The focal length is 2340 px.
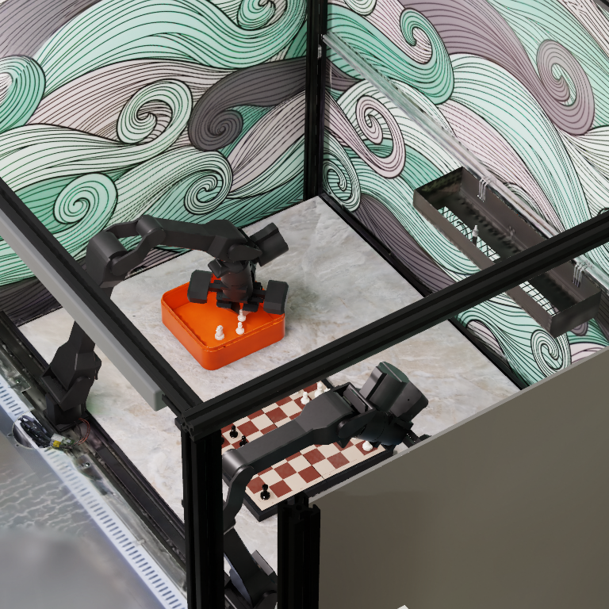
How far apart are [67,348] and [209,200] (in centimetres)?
59.8

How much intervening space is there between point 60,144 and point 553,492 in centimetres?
146.3

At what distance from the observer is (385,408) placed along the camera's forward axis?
3770mm

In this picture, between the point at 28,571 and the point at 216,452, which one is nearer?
the point at 216,452

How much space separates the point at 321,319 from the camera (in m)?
4.536

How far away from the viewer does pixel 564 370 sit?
3.124 meters

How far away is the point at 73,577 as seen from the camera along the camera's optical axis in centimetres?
405.6

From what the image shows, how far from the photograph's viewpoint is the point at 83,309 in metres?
3.182

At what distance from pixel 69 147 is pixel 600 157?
1.040m

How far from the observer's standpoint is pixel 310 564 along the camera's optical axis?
9.709 ft

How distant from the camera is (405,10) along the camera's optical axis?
14.135ft

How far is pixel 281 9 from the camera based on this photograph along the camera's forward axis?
450.3cm

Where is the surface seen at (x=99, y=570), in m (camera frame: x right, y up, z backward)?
(-0.356, -0.462, -4.068)

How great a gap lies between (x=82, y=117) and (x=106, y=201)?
22.8 centimetres

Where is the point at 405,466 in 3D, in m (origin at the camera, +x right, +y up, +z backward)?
(0.131, -0.210, -3.030)

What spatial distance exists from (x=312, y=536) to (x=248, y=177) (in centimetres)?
189.4

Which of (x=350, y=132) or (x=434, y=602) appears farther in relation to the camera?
(x=350, y=132)

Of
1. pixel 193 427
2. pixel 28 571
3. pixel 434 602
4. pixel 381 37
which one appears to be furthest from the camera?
pixel 381 37

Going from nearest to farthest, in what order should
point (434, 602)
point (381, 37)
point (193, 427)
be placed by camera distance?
point (193, 427), point (434, 602), point (381, 37)

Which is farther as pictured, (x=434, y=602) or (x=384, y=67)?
(x=384, y=67)

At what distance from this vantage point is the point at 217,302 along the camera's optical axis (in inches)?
174.35

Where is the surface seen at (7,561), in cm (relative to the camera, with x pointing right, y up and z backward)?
(-51.7, -44.8, -408.0)

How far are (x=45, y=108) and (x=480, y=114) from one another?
0.795m
